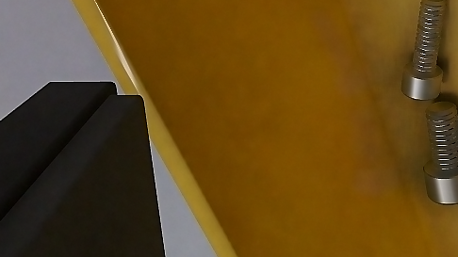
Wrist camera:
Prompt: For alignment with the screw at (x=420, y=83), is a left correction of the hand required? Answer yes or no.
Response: no

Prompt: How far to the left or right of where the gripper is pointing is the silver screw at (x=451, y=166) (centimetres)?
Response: To line the gripper up with the silver screw at (x=451, y=166), it needs to move 2.6 centimetres to the right.

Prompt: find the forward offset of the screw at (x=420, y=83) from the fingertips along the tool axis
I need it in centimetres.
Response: Along the tool axis, the screw at (x=420, y=83) sits beyond the tool tip by 7.5 centimetres.

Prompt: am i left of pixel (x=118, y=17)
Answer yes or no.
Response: no

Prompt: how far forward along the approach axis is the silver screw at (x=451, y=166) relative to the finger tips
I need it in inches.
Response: In the gripper's forward direction, the gap from the tips to the silver screw at (x=451, y=166) measures 3.0 inches.

